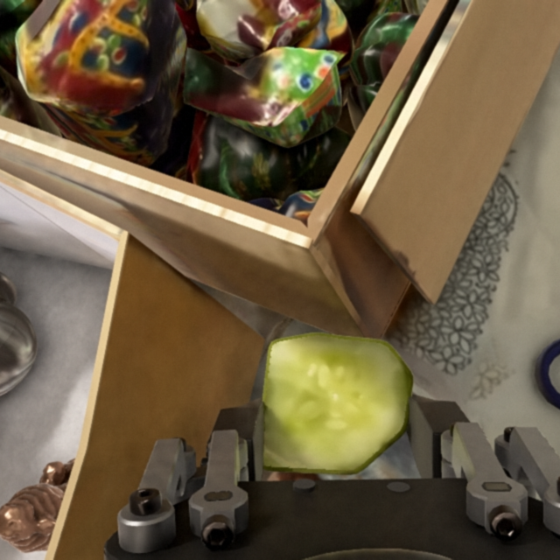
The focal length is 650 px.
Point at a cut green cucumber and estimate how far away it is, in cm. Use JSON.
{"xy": [338, 407], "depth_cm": 21.2}
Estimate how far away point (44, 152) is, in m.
0.204
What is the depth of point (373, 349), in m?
0.220
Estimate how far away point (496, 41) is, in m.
0.231
